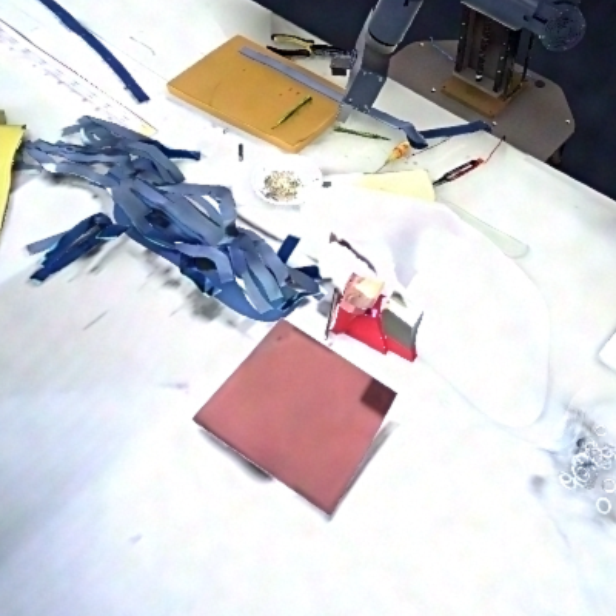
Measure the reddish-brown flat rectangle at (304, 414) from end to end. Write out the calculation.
Actual span ≈ 21.2 cm
Endpoints: (237, 368), (364, 455)
Span in pixels = √((364 − 237)² + (455 − 368)²) = 154 px
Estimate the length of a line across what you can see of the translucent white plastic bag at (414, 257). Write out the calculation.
Actual span ≈ 45.3 cm
Endpoints: (341, 184), (546, 390)
Span in pixels = √((546 − 341)² + (390 − 184)²) = 291 px
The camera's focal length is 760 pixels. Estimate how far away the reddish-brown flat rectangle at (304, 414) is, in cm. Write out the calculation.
Distance = focal length × actual span ÷ span in pixels = 760 × 21.2 ÷ 154 = 104.6 cm
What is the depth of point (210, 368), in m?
1.017
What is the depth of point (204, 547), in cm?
87.5
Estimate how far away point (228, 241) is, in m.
1.118
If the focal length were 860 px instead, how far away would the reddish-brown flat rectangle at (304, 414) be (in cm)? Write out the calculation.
Distance = focal length × actual span ÷ span in pixels = 860 × 21.2 ÷ 154 = 118.4 cm
